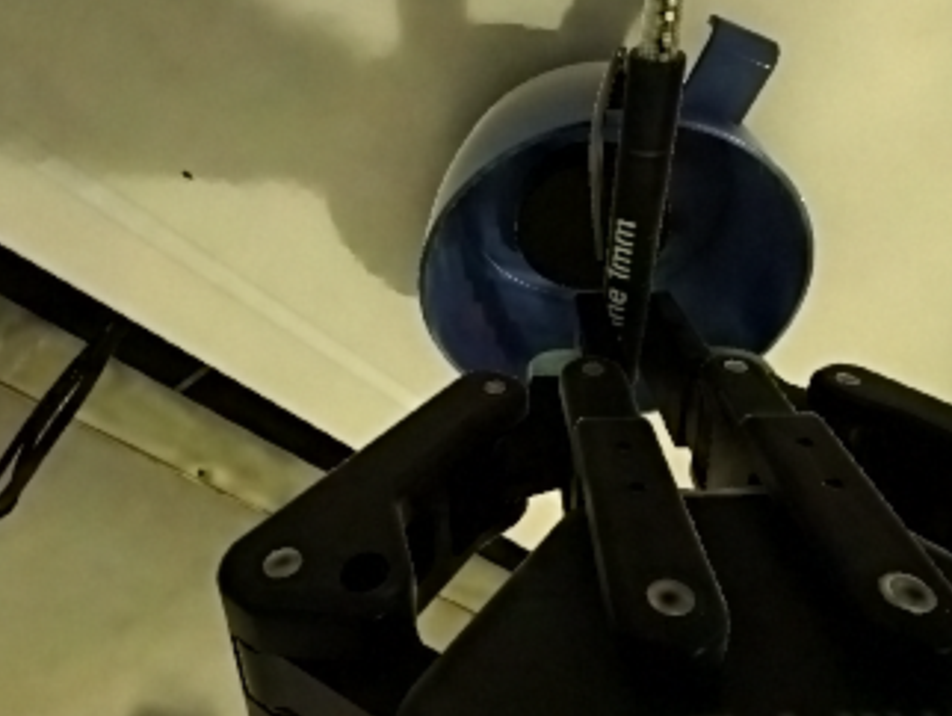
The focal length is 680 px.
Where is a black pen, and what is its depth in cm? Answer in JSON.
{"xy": [654, 128], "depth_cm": 12.7}
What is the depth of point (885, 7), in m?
0.189
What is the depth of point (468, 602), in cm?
45.2
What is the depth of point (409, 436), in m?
0.105
